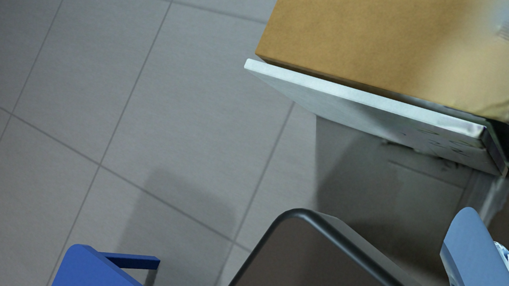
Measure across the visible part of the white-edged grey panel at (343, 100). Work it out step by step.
Actual span: about 48.4 cm
Edge pixels: (244, 67), (500, 154)
Span in the image = sqrt((500 - 244)^2 + (154 - 67)^2) = 270 px
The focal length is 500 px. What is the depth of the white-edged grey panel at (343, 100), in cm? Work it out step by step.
Depth = focal length * actual span / span in the image = 500 * 48.4 / 270 = 89.6 cm
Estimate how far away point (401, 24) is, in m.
0.825
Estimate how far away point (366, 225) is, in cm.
114.4
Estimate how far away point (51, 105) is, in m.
1.874
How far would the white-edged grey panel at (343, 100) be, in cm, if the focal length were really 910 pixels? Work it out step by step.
Depth = focal length * actual span / span in the image = 910 * 48.4 / 270 = 163.1 cm
